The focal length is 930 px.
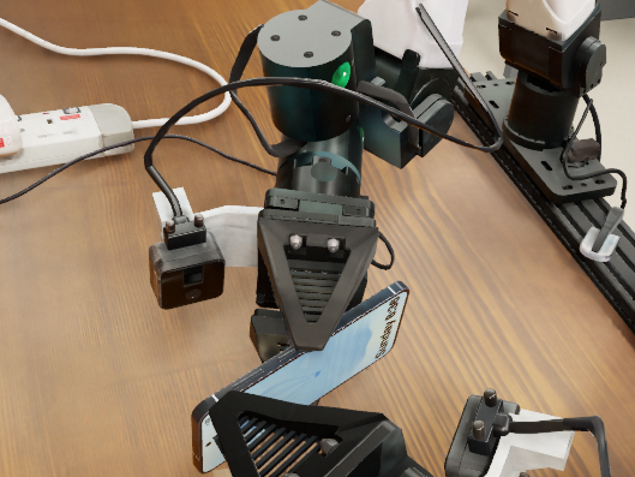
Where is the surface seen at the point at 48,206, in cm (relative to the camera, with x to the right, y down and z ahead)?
(-23.5, -2.7, 83.2)

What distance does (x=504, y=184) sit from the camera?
0.905 meters

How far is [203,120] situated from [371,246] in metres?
0.459

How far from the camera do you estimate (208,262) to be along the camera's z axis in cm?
55.6

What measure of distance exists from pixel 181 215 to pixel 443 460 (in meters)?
0.253

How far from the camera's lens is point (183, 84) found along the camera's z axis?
39.55 inches

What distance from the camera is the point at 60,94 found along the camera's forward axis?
973 millimetres

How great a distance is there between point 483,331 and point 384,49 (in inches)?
9.73

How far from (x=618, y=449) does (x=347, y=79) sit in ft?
1.093

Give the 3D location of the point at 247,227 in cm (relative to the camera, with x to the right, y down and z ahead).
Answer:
(-4.2, -0.6, 57.4)

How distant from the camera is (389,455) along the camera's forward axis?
0.361 m

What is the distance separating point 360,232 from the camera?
52.0cm

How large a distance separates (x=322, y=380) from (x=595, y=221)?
15.92 inches

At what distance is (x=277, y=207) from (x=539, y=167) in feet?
1.313

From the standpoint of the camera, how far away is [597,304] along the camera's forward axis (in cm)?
77.8

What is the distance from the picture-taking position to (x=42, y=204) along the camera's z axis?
2.732 feet

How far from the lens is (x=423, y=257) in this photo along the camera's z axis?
81.1 cm

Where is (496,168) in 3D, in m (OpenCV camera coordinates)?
(0.179, -0.069, 0.925)
